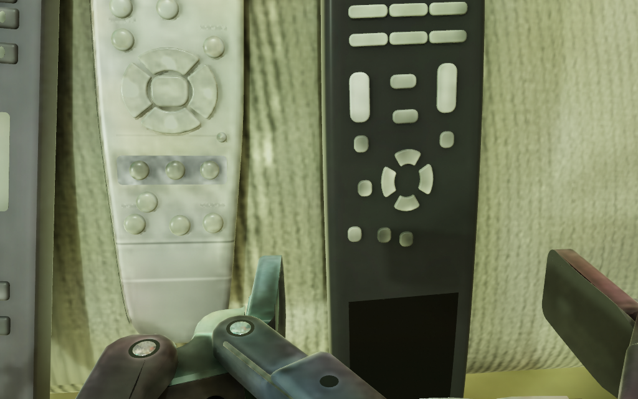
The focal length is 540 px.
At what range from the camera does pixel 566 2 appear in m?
0.214

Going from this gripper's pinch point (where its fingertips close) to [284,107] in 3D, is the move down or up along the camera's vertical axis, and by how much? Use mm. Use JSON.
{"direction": "up", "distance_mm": 56}

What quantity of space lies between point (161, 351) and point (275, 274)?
43 mm

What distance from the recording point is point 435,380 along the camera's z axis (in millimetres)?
223

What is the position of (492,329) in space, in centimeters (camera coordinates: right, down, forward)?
(8.3, 6.2, 26.2)

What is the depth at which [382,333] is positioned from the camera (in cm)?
21.0

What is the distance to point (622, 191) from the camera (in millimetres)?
246

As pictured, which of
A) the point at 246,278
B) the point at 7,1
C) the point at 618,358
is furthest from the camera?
the point at 246,278

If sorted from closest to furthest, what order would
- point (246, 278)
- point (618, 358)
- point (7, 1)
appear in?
point (618, 358) → point (7, 1) → point (246, 278)

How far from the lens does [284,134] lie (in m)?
0.208

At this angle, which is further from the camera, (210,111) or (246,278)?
(246,278)

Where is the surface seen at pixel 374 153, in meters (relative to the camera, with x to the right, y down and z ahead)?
(0.019, -0.016, 0.185)

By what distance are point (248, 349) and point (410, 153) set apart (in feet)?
0.334

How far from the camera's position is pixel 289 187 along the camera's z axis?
21.4cm

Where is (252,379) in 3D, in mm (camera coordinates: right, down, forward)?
(-12, 32, 98)

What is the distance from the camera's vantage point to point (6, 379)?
7.03 inches

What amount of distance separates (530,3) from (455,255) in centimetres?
10.3

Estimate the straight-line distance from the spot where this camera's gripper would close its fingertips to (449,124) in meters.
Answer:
0.052

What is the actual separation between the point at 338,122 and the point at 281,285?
0.209 ft

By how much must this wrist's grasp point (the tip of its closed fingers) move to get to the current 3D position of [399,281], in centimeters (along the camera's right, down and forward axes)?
(0.2, 0.9, 3.4)

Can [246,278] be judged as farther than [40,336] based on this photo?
Yes

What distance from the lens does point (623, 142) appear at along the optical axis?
9.36 inches

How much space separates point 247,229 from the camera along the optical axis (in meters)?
0.219

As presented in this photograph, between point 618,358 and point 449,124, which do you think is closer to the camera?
point 618,358

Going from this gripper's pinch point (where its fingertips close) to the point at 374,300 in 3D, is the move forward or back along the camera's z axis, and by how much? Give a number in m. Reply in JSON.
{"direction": "forward", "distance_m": 0.035}

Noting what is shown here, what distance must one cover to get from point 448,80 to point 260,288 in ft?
0.310

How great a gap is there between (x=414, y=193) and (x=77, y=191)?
0.125 meters
